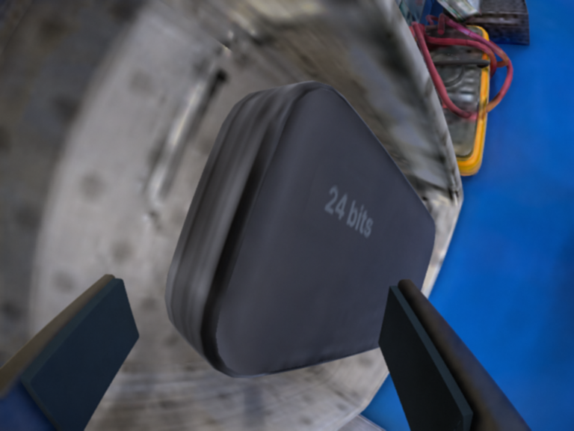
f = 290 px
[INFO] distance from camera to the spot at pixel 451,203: 23.4 cm
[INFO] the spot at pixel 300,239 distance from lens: 9.1 cm
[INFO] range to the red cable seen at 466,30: 20.2 cm
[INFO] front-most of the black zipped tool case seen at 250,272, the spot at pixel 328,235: the black zipped tool case seen at 250,272
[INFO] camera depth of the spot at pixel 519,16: 17.8 cm
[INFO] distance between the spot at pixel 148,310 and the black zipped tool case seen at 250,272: 9.2 cm
